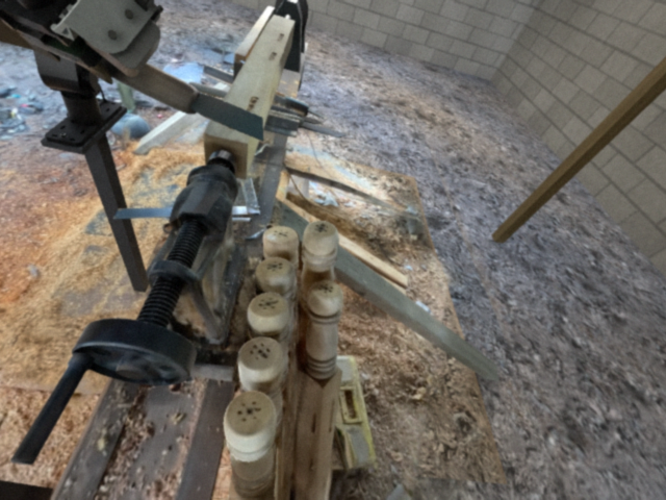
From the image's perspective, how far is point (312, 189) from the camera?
6.803ft

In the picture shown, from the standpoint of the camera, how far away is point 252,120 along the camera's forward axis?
0.993ft

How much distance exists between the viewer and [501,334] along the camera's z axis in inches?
65.62

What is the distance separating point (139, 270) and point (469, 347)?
1366mm

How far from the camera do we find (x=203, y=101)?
303 mm

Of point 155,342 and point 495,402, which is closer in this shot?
point 155,342

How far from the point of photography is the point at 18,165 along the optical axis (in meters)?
1.502

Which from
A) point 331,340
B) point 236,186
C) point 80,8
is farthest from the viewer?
point 331,340

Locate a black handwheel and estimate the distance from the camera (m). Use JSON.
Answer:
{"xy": [176, 355], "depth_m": 0.244}

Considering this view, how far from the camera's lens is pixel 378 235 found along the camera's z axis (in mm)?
1947

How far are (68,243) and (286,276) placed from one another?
50.24 inches

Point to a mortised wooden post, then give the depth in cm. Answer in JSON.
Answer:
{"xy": [255, 79], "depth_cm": 61.2}

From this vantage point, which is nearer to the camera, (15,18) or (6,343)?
(15,18)

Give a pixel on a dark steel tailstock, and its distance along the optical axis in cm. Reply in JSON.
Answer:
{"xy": [205, 309], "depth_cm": 36.2}

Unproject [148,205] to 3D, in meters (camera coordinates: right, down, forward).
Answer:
(-0.921, -0.220, 1.451)

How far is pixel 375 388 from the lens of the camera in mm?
1270

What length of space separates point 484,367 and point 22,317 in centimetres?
182.9

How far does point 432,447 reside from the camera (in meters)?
1.205

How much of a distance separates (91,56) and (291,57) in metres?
1.102

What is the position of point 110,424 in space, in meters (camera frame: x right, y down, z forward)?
(-0.267, 0.209, 0.348)
